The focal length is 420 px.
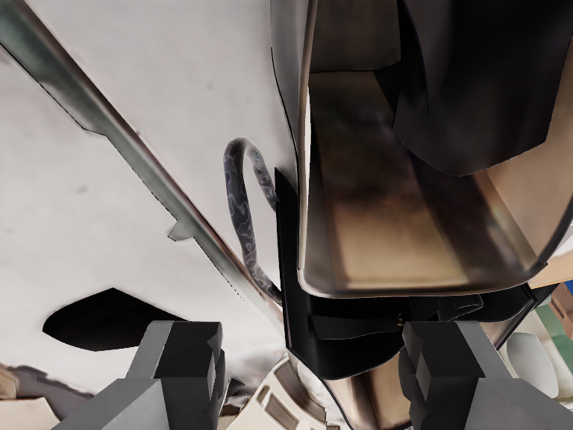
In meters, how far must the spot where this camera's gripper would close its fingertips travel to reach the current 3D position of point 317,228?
0.149

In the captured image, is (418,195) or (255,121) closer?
(418,195)

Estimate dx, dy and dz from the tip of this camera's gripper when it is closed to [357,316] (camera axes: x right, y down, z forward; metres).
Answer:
(0.056, 0.060, 0.266)

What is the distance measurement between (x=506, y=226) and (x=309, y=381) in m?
0.650

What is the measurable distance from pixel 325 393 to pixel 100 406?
87.5cm

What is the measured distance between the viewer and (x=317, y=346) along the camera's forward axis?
0.338 meters

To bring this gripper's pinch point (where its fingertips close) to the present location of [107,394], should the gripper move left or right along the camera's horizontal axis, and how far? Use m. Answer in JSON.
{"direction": "left", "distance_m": 0.036}

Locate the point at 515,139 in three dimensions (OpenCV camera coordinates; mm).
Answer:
(98, -33, 180)

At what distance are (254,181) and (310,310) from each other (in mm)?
168

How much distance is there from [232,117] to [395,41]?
0.160 metres

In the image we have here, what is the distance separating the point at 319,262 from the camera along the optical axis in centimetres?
22.6

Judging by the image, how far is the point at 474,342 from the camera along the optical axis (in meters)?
0.081

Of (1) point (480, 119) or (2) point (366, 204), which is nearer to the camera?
(1) point (480, 119)

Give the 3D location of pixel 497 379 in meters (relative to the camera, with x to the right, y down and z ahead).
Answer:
(0.037, 0.029, 0.073)

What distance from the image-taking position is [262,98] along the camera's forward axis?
0.388m

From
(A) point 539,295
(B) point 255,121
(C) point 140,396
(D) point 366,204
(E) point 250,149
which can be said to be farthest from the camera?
(A) point 539,295

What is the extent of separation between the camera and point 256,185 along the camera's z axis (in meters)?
0.467

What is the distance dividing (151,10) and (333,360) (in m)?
0.310

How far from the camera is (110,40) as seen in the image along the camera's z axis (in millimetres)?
337

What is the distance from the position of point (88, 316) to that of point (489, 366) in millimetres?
619

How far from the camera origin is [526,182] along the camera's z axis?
0.214 meters

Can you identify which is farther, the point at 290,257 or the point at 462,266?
the point at 290,257

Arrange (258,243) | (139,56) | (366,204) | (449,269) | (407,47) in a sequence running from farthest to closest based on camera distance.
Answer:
(258,243), (139,56), (366,204), (449,269), (407,47)

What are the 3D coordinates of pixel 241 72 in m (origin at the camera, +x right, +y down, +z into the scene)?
(-0.040, -0.125, 0.367)

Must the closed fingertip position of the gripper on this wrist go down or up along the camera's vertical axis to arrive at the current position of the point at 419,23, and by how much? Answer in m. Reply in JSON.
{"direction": "up", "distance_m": 0.096}

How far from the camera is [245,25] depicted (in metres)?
0.338

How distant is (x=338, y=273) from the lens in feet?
0.740
